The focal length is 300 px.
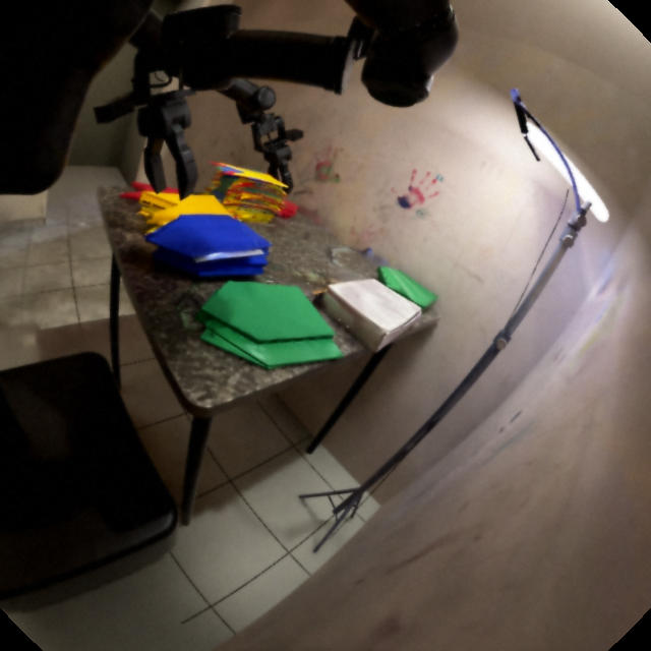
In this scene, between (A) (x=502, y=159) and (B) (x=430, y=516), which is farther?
(A) (x=502, y=159)

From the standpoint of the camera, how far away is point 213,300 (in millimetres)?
372

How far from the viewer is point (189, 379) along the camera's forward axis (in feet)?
0.904

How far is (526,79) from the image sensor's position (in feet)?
1.607

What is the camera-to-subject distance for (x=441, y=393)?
83.6cm

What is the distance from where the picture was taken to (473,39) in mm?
533

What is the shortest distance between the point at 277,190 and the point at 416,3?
669mm

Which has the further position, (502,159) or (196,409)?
(502,159)

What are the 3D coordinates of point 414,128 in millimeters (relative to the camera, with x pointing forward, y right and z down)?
(747, 274, -606)

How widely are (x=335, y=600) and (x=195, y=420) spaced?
41.5cm

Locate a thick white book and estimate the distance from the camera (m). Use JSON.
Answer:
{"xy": [379, 321], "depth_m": 0.486}

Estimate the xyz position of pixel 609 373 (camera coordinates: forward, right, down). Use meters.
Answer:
(0.235, 0.339, 0.058)

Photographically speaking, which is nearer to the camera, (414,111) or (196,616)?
(196,616)

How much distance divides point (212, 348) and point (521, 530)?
1.252 feet

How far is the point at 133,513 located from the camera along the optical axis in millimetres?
437

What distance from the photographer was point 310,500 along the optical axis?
95.6 centimetres

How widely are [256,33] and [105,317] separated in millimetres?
1411

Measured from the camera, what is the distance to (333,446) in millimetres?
1158

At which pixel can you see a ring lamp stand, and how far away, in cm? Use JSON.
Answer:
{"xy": [507, 332], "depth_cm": 46.8}
